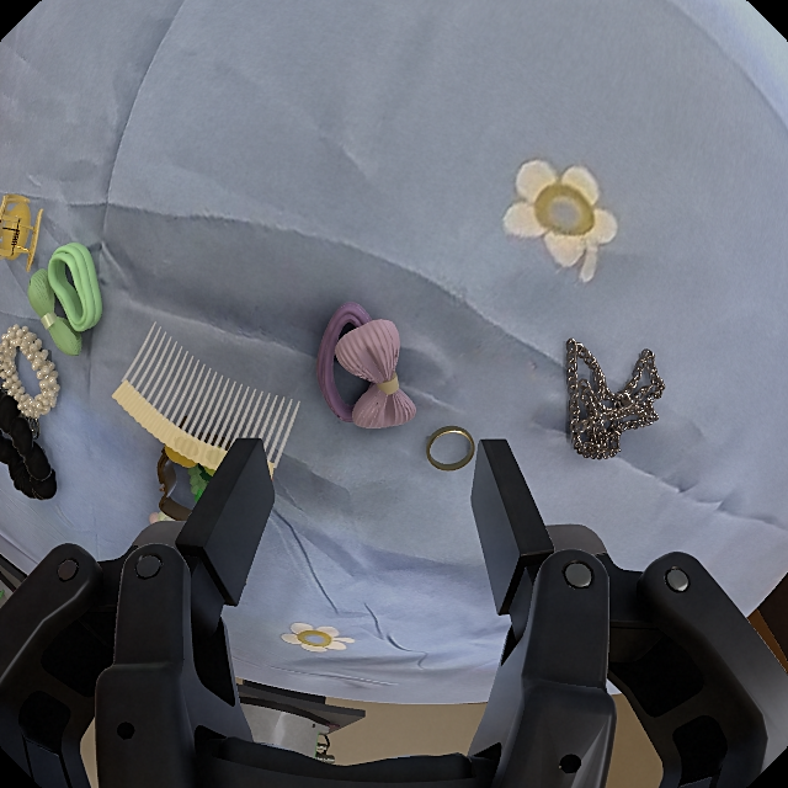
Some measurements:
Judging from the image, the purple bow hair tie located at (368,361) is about 5.0 centimetres long.
